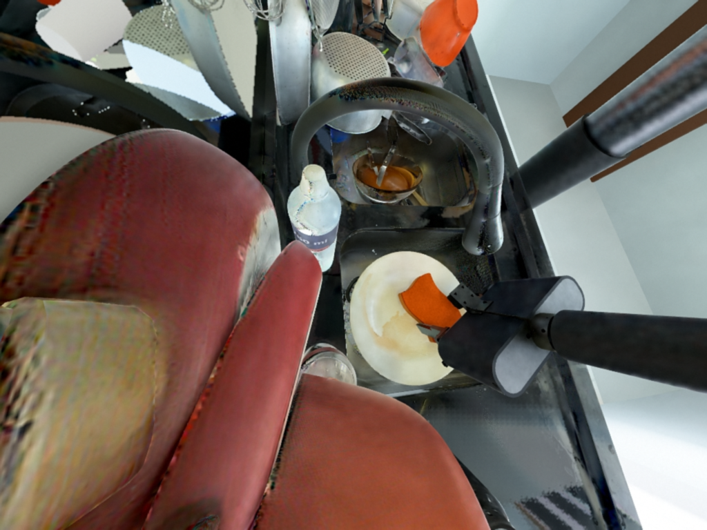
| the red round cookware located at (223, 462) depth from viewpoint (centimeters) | 4.8 |
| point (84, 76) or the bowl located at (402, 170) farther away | bowl located at (402, 170) |
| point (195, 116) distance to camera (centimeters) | 13.4 |
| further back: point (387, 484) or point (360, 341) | point (360, 341) |
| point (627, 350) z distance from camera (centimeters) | 15.0 |
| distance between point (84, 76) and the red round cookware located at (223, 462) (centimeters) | 12.3 |
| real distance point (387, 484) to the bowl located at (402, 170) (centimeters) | 67.7 |
